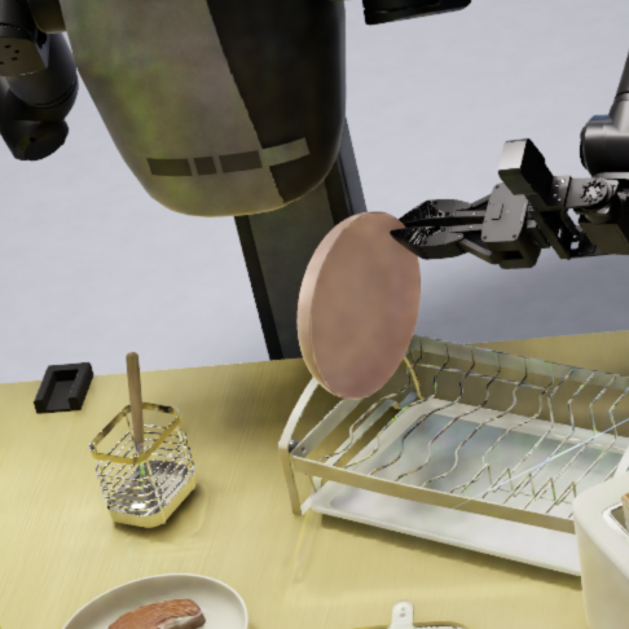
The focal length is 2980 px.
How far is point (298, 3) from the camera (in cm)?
323.5
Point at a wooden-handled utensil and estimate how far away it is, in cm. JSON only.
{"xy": [131, 365], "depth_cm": 338.4}
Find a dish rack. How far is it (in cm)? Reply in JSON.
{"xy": [295, 447], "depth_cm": 329.4}
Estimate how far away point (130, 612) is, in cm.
319.7
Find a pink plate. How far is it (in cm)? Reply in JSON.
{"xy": [375, 335], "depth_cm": 335.0}
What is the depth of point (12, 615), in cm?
326.7
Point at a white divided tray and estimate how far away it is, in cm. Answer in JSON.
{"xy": [407, 615], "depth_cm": 310.0}
